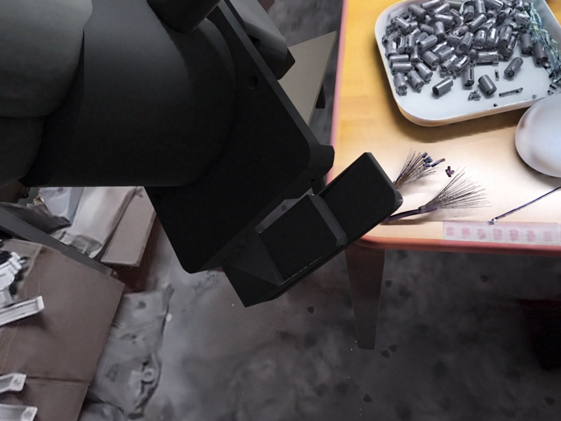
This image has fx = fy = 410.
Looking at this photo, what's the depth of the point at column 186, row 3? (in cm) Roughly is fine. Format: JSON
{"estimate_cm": 10}
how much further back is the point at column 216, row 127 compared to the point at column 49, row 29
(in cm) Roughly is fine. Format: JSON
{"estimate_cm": 4}
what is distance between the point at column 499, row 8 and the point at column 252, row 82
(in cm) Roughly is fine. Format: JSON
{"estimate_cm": 33}
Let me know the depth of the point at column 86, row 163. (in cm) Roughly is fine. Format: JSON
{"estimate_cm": 10}
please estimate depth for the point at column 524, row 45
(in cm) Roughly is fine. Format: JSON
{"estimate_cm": 33}
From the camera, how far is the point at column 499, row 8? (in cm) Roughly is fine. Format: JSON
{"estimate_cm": 34}
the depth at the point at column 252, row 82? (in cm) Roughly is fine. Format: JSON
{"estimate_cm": 12}
